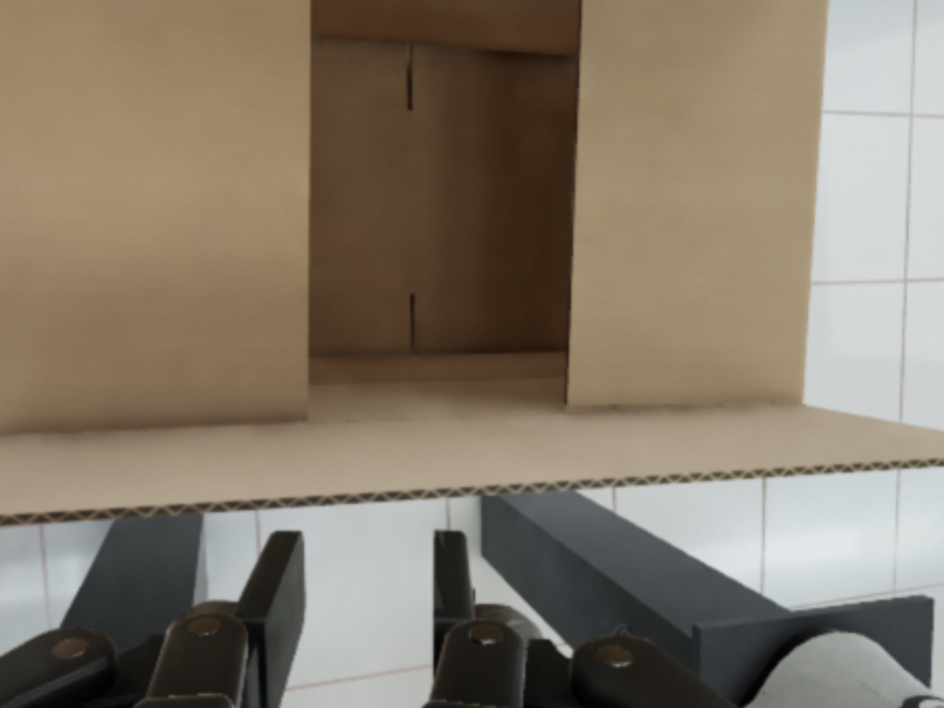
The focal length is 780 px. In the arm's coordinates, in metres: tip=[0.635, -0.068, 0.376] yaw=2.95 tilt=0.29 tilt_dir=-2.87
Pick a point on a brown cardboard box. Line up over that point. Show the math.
Brown cardboard box: at (109, 113)
Going straight down, the gripper lands at: (271, 382)
Offset right in the picture ≈ -0.068 m
Offset up in the picture ≈ 0.123 m
Picture right, in the arm's axes = (cos(yaw), sin(yaw)) = (cos(2.95), sin(2.95)) = (-0.982, 0.190)
Picture up, in the arm's axes = (-sin(yaw), cos(yaw)) = (-0.190, -0.982)
Move = offset right * picture right + offset up * picture up = -0.068 * (-0.982, 0.190) + 0.123 * (-0.190, -0.982) = (0.043, -0.134) m
New position = tip + move = (0.635, -0.068) + (0.043, -0.134) = (0.678, -0.202) m
Distance to move = sqrt(0.043^2 + (-0.134)^2) = 0.141 m
Already lined up (within 0.02 m)? 0.141 >= 0.02, so no
